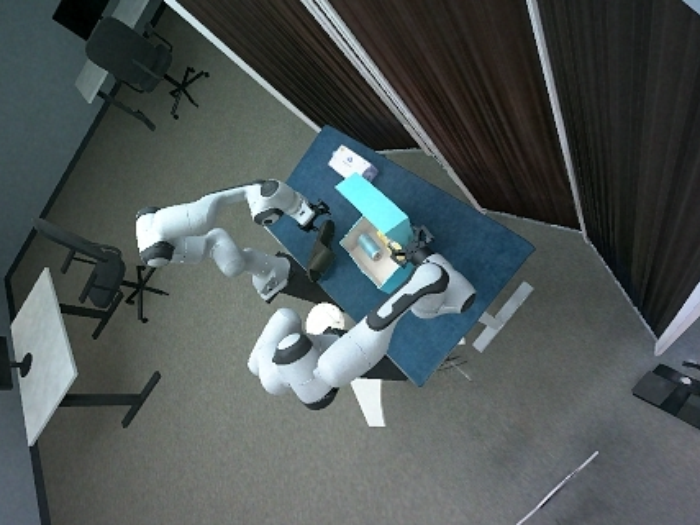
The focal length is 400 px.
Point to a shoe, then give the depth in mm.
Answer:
(315,264), 1675 mm

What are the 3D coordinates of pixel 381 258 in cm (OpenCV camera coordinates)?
(12.4, -1.6, 161.7)

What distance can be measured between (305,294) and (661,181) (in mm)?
1580

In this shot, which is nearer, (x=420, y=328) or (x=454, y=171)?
(x=420, y=328)

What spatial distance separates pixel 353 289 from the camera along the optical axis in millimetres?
1656

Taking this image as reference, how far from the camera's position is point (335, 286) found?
5.611 feet

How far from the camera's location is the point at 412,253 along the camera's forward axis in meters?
1.258

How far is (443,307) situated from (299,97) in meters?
1.590

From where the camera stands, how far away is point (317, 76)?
1.967m

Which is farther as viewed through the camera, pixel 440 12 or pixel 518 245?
pixel 518 245

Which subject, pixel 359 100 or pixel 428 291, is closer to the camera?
pixel 428 291

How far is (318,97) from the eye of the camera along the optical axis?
2.143m

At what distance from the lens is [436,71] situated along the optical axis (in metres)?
1.112

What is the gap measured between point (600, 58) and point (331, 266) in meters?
1.264

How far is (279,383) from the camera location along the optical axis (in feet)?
3.522

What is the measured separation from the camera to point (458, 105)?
124.5cm

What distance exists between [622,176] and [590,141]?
0.121 meters

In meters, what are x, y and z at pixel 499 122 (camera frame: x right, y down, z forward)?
(0.456, -0.430, 1.241)
